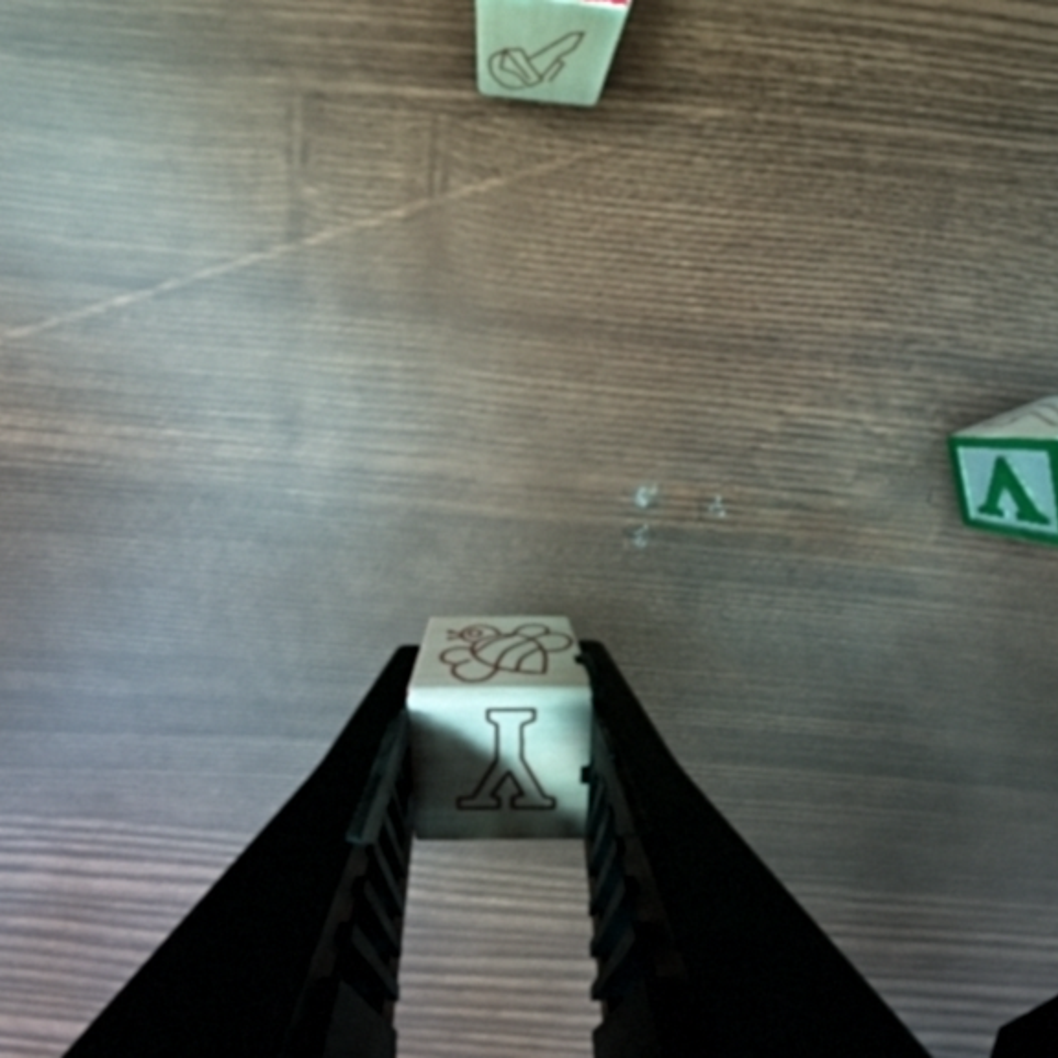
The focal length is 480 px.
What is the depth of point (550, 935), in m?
0.177
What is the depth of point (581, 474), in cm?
14.1
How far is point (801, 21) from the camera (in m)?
0.119
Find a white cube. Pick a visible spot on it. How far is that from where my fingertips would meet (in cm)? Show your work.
Where the fingertips would meet: pixel (499, 662), depth ≈ 10.1 cm
White cube: pixel (506, 752), depth ≈ 7.8 cm
Forward = object depth - fingertip depth = 7.8 - 10.1 = -2.3 cm
Right of the fingertips ≈ 0.1 cm
Down from the fingertips ≈ 0.9 cm
Straight-line distance = sqrt(forward^2 + right^2 + down^2) = sqrt((-2.3)^2 + 0.1^2 + 0.9^2) = 2.5 cm
